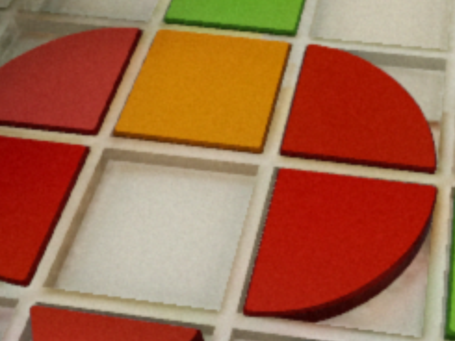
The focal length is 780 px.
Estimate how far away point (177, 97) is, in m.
0.137
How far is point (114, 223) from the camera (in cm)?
12.5
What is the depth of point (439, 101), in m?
0.142
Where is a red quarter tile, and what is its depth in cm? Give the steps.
Location: (303, 251)
Edge pixels: (260, 241), (411, 259)
Span in pixels = sqrt((411 - 260)^2 + (259 - 241)^2) = 152 px
Physical span: about 2.3 cm
Depth = focal length * physical span / span in pixels = 780 * 2.3 / 152 = 11.8 cm
